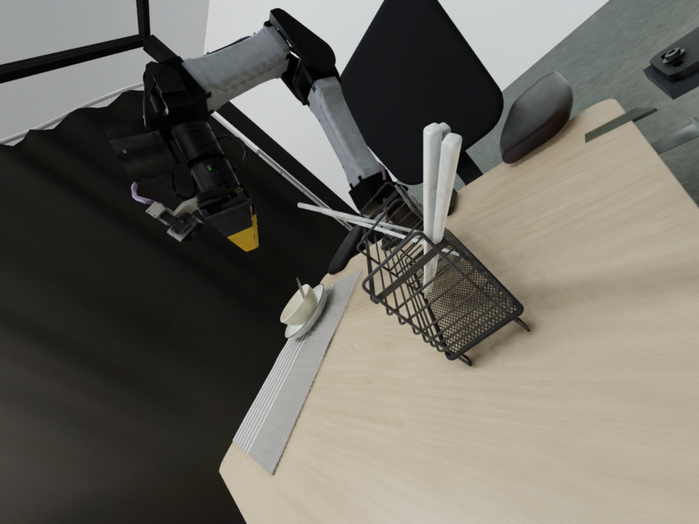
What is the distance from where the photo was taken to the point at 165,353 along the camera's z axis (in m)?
1.249

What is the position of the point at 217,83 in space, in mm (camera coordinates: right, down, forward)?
(-204, -275, 385)

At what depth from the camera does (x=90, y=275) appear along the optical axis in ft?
4.031

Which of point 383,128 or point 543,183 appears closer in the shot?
point 543,183

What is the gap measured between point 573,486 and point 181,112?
21.66 inches

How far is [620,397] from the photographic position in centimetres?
15.5

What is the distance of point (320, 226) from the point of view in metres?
2.149

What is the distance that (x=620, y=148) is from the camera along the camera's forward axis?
267 mm

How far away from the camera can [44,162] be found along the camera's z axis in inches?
51.61

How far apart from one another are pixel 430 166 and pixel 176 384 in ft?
5.203

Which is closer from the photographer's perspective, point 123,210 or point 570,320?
point 570,320

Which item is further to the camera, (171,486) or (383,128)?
(171,486)

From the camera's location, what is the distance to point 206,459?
3.917 feet

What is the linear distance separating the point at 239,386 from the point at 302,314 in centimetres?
105.5

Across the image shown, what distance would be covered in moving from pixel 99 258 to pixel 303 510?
161.8 centimetres

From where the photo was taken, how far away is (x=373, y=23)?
761 millimetres

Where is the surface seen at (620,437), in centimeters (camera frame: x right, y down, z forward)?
(15.7, 10.2, 14.5)
